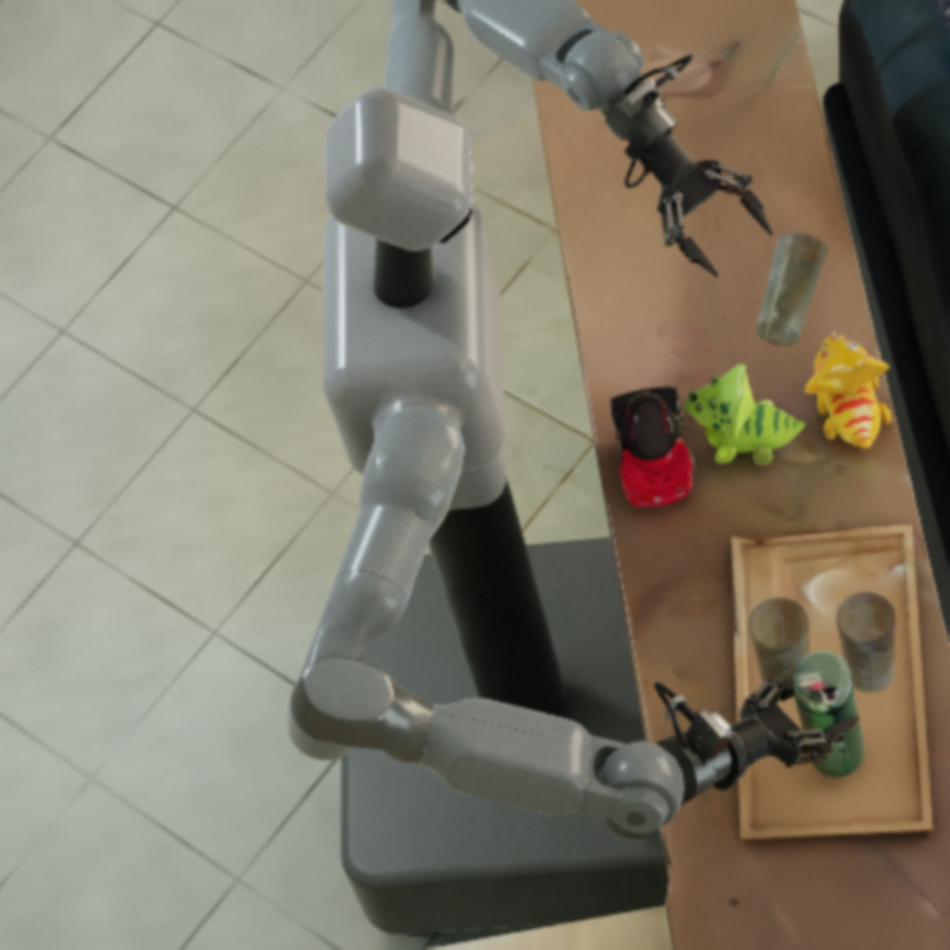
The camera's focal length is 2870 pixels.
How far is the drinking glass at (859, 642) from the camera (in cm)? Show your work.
Actual size ≈ 6.2 cm
Edge pixels: (841, 642), (894, 642)
Size in pixels = 894 - 841 = 53 px
Depth = focal length × actual size / size in pixels = 2870 × 6.2 / 53 = 335.7 cm
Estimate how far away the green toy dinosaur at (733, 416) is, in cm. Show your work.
Actual size ≈ 12.4 cm
Edge pixels: (704, 387), (771, 454)
Size in pixels = √((771 - 704)² + (454 - 387)²) = 95 px
Depth = focal length × actual size / size in pixels = 2870 × 12.4 / 95 = 374.6 cm
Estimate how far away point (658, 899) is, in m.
4.310
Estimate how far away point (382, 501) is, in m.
3.313
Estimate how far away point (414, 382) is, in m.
3.384
